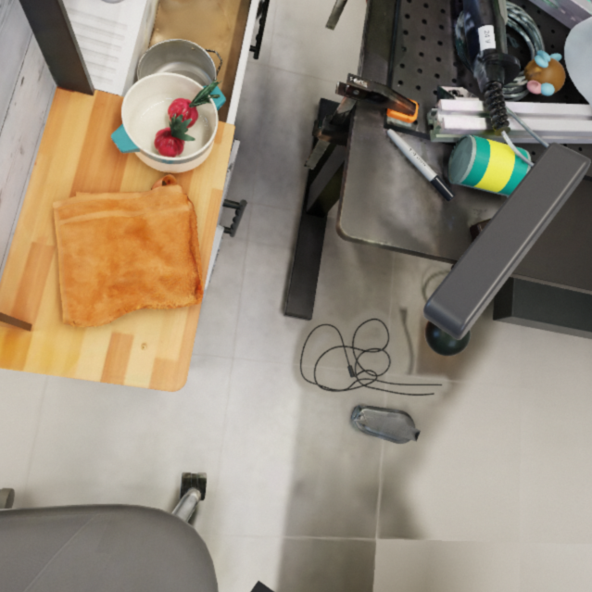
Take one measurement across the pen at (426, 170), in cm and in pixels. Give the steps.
True size ≈ 12.0 cm
Opposite edges: (389, 129), (451, 198)
Size in the image = √((451 - 389)² + (198 - 129)²) = 93 px
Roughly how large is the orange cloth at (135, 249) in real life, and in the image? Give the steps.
True size ≈ 17.6 cm
Opposite edges: (59, 264), (198, 238)
Size in the image = √((198 - 59)² + (264 - 238)²) = 141 px
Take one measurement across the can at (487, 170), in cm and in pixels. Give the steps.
True size ≈ 6.2 cm
Opposite edges: (483, 190), (495, 140)
Size in the image = √((495 - 483)² + (190 - 140)²) = 51 px
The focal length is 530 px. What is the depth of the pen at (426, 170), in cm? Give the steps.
Distance from the camera = focal length × true size / size in the image = 530 × 12.0 / 93 = 68.4 cm
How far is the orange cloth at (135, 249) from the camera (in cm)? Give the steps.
Distance from the camera = focal length × true size / size in the image = 530 × 17.6 / 141 = 66.2 cm
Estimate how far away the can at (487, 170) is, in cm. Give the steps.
Distance from the camera = focal length × true size / size in the image = 530 × 6.2 / 51 = 64.4 cm
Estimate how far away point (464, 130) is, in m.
0.67
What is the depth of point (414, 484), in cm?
135.7
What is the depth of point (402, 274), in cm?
145.7
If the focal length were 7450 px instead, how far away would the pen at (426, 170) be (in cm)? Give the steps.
Distance from the camera = focal length × true size / size in the image = 7450 × 12.0 / 93 = 961.3 cm
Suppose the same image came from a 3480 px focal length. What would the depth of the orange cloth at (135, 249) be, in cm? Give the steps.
Distance from the camera = focal length × true size / size in the image = 3480 × 17.6 / 141 = 434.4 cm
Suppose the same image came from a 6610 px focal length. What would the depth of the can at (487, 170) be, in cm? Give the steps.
Distance from the camera = focal length × true size / size in the image = 6610 × 6.2 / 51 = 803.6 cm
